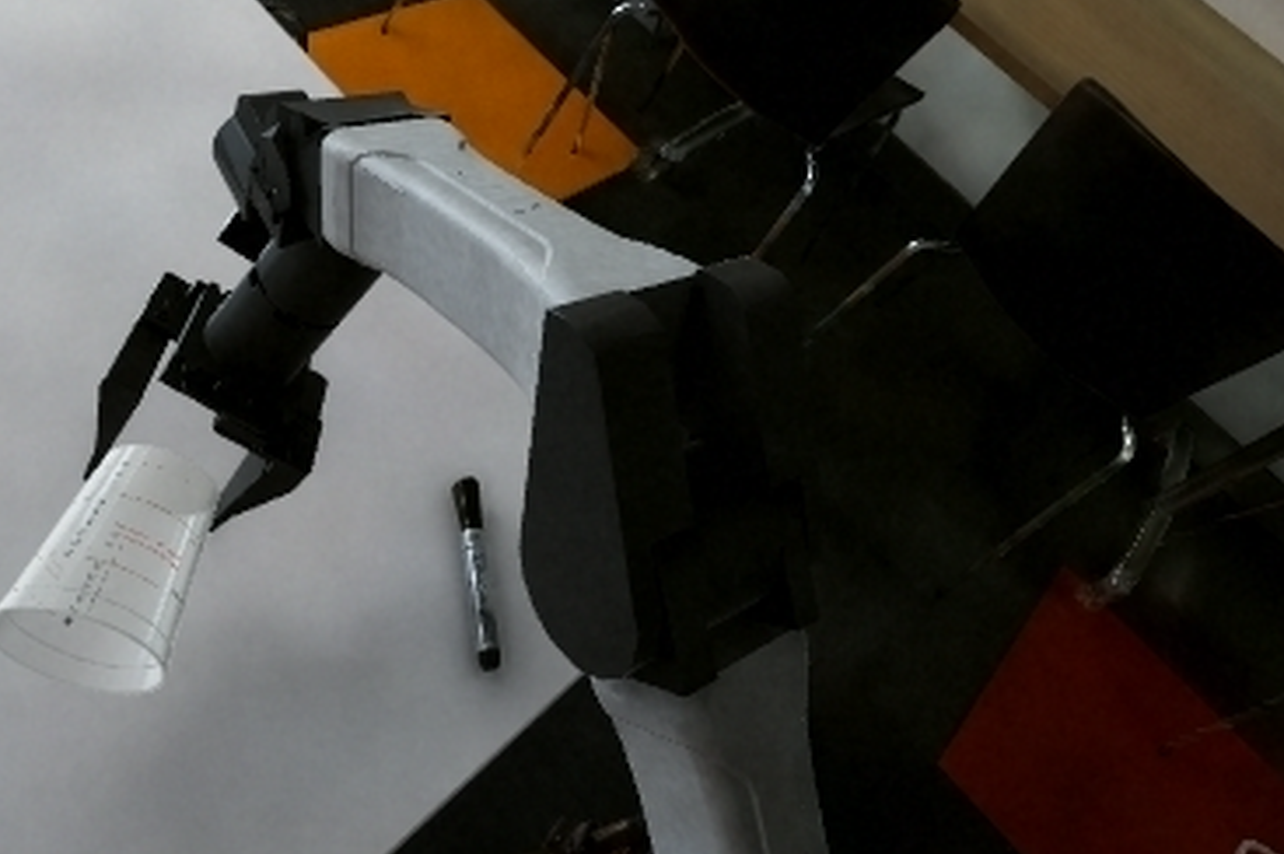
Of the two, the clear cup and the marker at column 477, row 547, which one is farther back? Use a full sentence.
From the camera's viewpoint, the farther of the clear cup and the marker at column 477, row 547 is the marker.
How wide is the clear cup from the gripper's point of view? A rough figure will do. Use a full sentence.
Width-wise, the clear cup comes in at 8 cm.
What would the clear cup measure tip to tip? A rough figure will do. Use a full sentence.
End to end, the clear cup spans about 14 cm.
